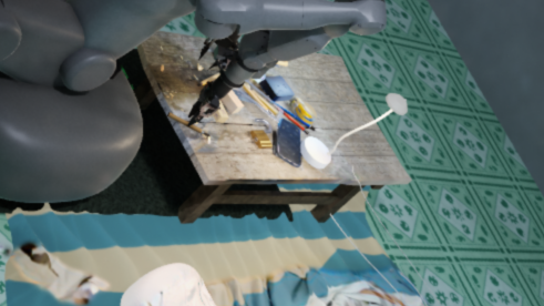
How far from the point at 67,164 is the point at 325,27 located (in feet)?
2.312

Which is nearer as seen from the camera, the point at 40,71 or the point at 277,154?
the point at 40,71

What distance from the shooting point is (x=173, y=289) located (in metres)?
3.015

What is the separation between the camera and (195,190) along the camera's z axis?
345.9 cm

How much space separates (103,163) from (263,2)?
0.608m

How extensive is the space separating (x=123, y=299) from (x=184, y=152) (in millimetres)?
670

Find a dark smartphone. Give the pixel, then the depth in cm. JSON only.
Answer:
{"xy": [291, 148], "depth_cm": 341.1}

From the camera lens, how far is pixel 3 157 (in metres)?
2.769

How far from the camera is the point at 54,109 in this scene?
2868mm

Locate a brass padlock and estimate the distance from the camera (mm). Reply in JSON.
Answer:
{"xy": [264, 142], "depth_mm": 3326}

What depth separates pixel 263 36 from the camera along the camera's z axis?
2.959 m

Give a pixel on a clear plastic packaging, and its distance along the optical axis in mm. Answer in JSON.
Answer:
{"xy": [276, 115], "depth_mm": 3450}

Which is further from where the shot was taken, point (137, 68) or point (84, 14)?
point (137, 68)

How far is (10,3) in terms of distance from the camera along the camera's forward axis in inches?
102.94

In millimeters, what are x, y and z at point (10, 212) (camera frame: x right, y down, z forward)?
(-659, 149, 2965)

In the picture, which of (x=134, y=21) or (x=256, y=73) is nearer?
(x=134, y=21)

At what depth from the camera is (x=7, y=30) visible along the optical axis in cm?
256.9

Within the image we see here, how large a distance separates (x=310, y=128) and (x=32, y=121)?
102.7 cm

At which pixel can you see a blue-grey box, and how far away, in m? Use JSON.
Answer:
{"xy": [283, 93], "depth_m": 3.533}

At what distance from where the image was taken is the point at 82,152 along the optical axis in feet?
9.418

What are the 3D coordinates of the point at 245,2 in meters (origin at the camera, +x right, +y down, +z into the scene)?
(-0.059, -0.335, 2.629)
